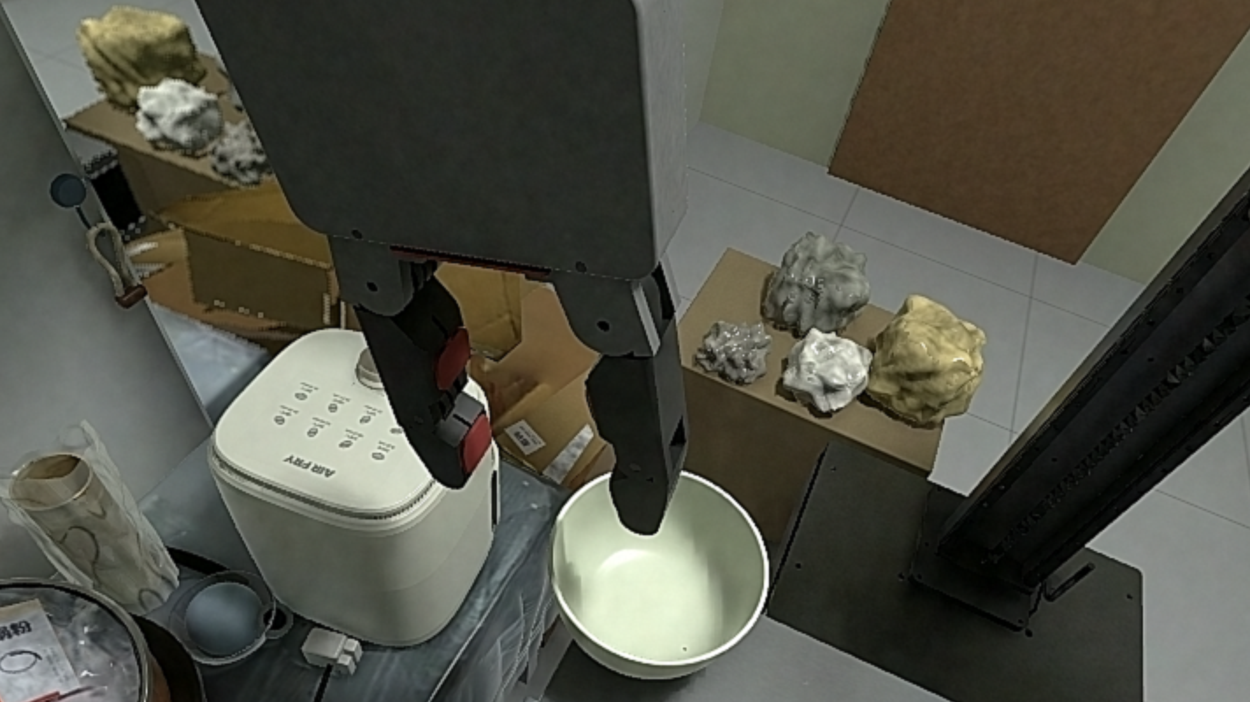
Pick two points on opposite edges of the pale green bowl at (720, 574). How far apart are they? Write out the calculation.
True size ~ 14.7 cm
Opposite edges: (549, 577), (768, 572)
Size in the image = sqrt((768 - 549)**2 + (577 - 572)**2) = 219 px
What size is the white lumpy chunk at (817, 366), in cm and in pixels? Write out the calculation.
True size ~ 14.4 cm
Opposite edges: (788, 353), (863, 388)
Size in the image = sqrt((863 - 788)**2 + (388 - 353)**2) = 83 px
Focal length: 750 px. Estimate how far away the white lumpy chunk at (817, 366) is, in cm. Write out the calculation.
Distance from the camera = focal length * true size / size in the image = 750 * 14.4 / 83 = 130.1 cm
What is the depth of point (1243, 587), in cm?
168.6
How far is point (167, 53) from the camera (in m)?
0.661
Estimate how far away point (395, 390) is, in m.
0.419
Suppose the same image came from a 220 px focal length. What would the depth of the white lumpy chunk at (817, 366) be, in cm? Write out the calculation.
Distance from the camera = focal length * true size / size in the image = 220 * 14.4 / 83 = 38.2 cm
